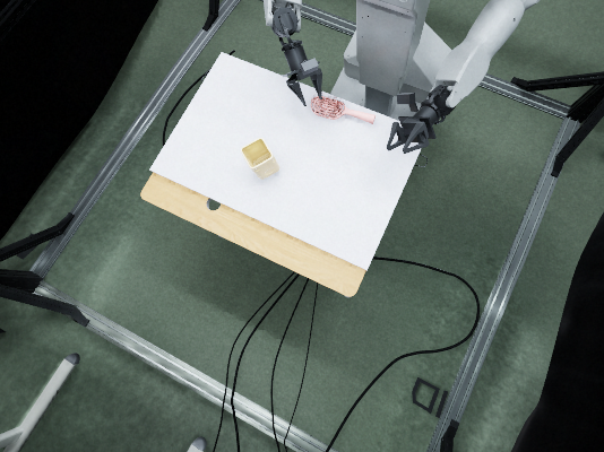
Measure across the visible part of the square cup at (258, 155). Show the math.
Physical size ≈ 12.2 cm
Edges: (250, 142), (270, 176)
Apparent size = √((270 − 250)² + (176 − 142)²) = 39 px
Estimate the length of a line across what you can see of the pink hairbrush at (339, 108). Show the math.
Physical size ≈ 22.1 cm
Edges: (311, 104), (375, 115)
Apparent size = √((375 − 311)² + (115 − 104)²) = 65 px
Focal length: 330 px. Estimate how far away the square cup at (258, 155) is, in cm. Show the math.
Distance = focal length × physical size ÷ apparent size = 330 × 12.2 ÷ 39 = 103.2 cm
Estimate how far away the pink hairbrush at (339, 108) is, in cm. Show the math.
Distance = focal length × physical size ÷ apparent size = 330 × 22.1 ÷ 65 = 112.2 cm
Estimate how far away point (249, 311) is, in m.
1.61
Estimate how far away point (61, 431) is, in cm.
152.7
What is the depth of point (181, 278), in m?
1.66
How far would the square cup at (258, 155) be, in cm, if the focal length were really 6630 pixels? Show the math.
Distance = focal length × physical size ÷ apparent size = 6630 × 12.2 ÷ 39 = 2074.0 cm
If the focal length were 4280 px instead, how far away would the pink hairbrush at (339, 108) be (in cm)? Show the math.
Distance = focal length × physical size ÷ apparent size = 4280 × 22.1 ÷ 65 = 1455.2 cm
